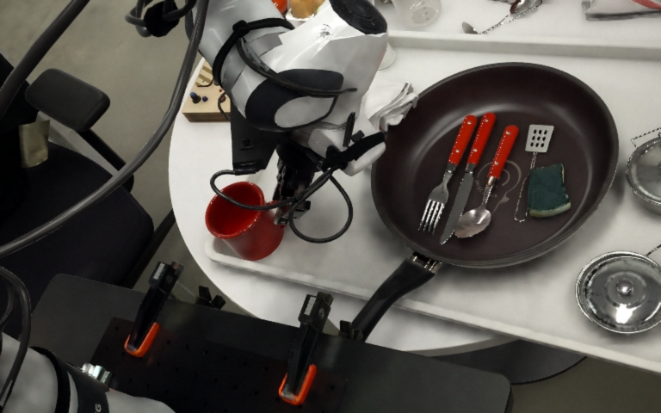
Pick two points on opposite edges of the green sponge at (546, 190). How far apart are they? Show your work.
True size ≈ 4.5 cm
Edges: (527, 194), (564, 188)
Apparent size = √((564 - 527)² + (194 - 188)²) = 37 px
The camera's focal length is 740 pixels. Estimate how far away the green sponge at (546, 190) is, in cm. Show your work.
Distance from the camera = focal length × true size / apparent size = 740 × 4.5 / 37 = 90.0 cm
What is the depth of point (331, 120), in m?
0.838
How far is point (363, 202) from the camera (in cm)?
104.7
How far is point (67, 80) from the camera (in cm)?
158.2
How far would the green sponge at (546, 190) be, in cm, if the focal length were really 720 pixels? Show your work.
Distance from the camera = focal length × true size / apparent size = 720 × 4.5 / 37 = 87.6 cm
